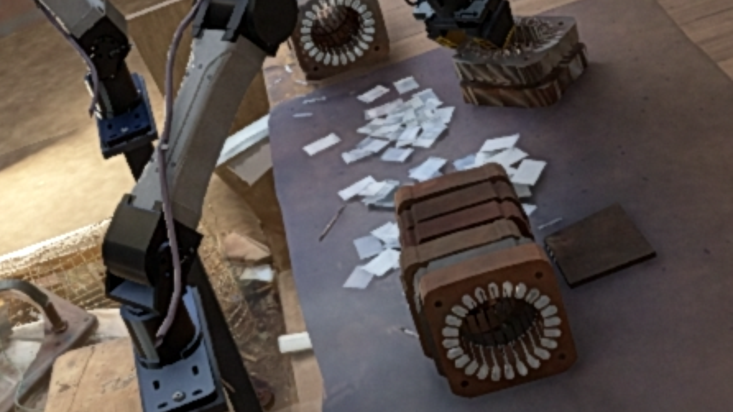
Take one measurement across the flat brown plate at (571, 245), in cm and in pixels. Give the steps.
Real size ≈ 8.9 cm
Opposite edges: (557, 267), (638, 228)
Size in the image = √((638 - 557)² + (267 - 228)²) = 90 px
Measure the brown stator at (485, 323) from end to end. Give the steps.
Real size ≈ 11.2 cm
Opposite edges: (434, 338), (563, 302)
Size in the image = √((563 - 434)² + (338 - 302)²) = 134 px
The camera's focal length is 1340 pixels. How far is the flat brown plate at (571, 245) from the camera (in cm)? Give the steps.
Depth = focal length × real size / size in the image = 1340 × 8.9 / 90 = 132.5 cm
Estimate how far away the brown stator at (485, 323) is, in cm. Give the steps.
Depth = focal length × real size / size in the image = 1340 × 11.2 / 134 = 112.0 cm
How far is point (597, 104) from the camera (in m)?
1.527
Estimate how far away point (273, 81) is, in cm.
187.9
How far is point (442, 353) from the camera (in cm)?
115.1
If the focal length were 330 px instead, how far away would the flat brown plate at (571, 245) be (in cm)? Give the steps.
Depth = focal length × real size / size in the image = 330 × 8.9 / 90 = 32.6 cm
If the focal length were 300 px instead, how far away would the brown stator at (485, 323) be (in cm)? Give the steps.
Depth = focal length × real size / size in the image = 300 × 11.2 / 134 = 25.1 cm
